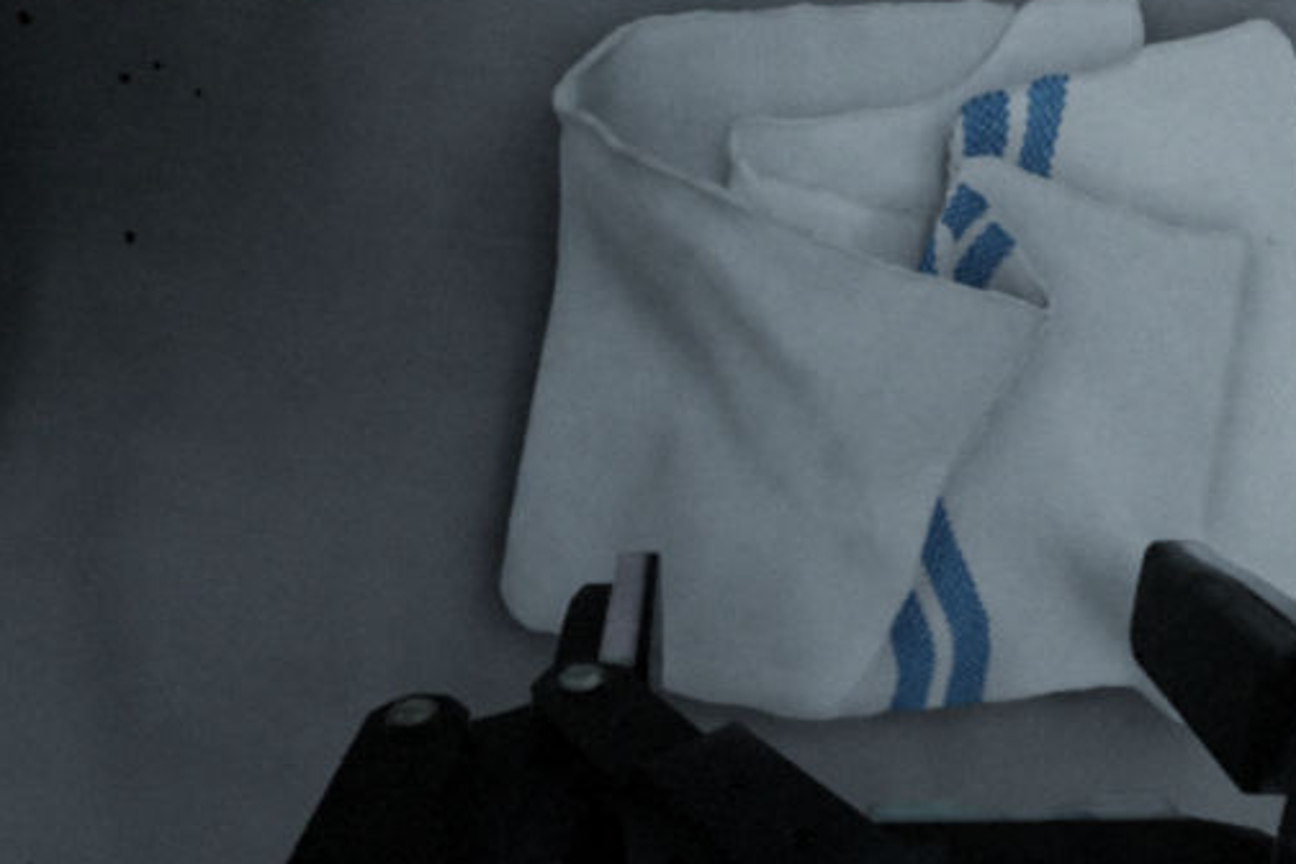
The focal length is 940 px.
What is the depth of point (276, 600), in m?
0.26
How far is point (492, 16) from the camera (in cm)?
21.8
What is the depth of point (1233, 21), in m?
0.22
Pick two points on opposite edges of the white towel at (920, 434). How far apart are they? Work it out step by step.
Physical size ≈ 17.2 cm
Edge pixels: (917, 711), (926, 2)
Size in pixels = √((926 - 917)² + (711 - 2)²) = 709 px
